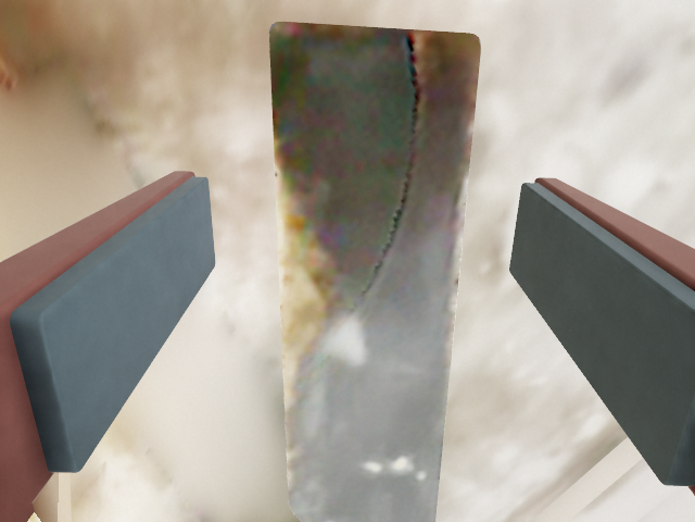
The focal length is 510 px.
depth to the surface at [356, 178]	4.8 inches
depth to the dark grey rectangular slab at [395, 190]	4.8 inches
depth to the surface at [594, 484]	6.0 inches
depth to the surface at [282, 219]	5.0 inches
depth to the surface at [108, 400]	2.4 inches
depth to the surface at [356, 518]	6.4 inches
